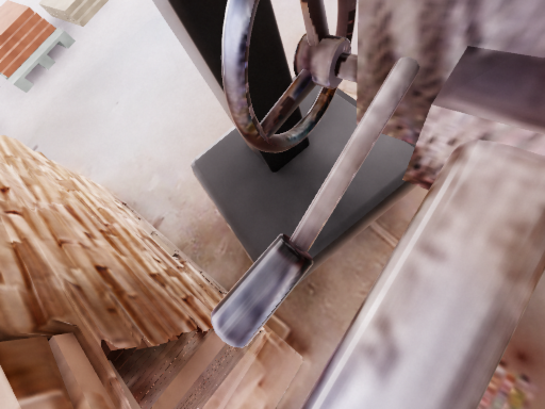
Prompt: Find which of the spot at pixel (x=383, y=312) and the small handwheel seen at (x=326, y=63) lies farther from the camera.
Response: the small handwheel seen at (x=326, y=63)

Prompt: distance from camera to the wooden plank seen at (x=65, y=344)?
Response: 0.27m

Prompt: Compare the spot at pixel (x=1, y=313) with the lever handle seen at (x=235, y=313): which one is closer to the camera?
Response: the lever handle seen at (x=235, y=313)

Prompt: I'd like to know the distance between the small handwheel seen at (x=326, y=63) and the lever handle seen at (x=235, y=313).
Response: 0.16m

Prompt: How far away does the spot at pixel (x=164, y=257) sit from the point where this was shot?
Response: 0.74m

